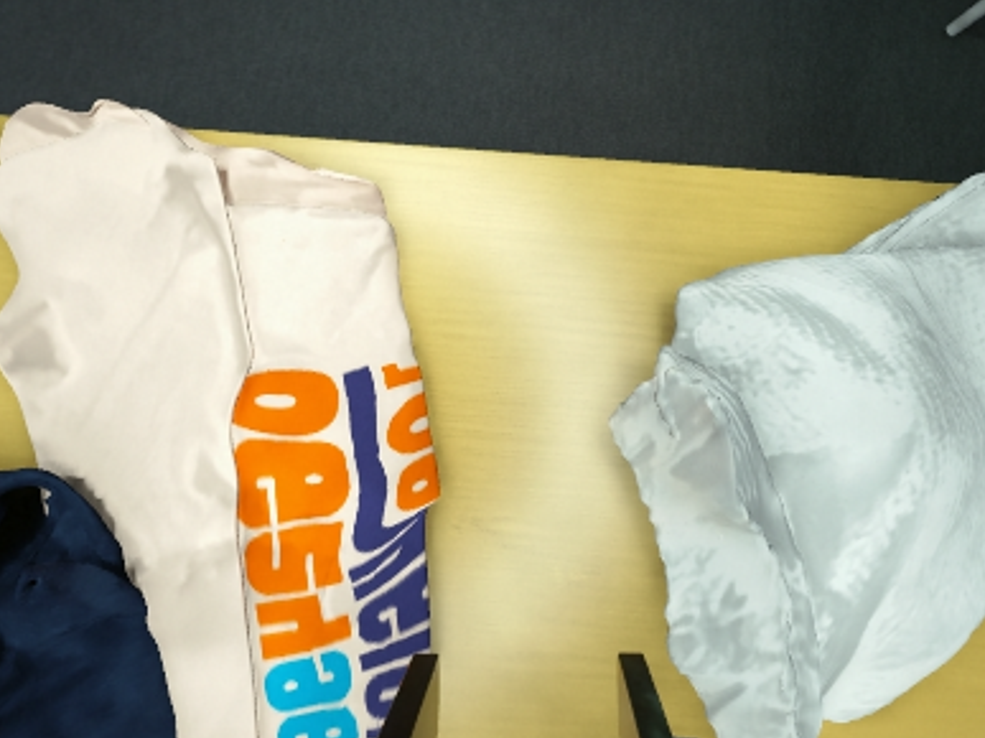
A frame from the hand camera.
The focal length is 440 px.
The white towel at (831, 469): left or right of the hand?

right

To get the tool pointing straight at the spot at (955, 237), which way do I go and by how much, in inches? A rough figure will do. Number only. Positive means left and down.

(-9, -6)

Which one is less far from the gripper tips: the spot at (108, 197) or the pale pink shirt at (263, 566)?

pale pink shirt

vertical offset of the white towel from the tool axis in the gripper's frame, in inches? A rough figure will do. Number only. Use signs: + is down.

-2

